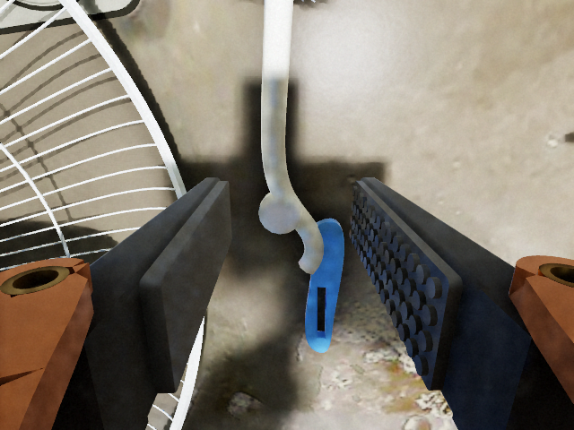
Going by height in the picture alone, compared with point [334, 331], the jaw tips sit higher.
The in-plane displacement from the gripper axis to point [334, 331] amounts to 0.031 metres right and 0.105 metres down.
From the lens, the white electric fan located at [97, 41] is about 0.132 metres away.
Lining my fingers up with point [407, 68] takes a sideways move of 0.056 metres right.
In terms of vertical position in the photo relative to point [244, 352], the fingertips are further up.
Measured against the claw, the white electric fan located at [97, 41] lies left.
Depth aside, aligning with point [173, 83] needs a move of 0.056 metres left and 0.042 metres up.
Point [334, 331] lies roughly 0.132 metres from the fingertips.
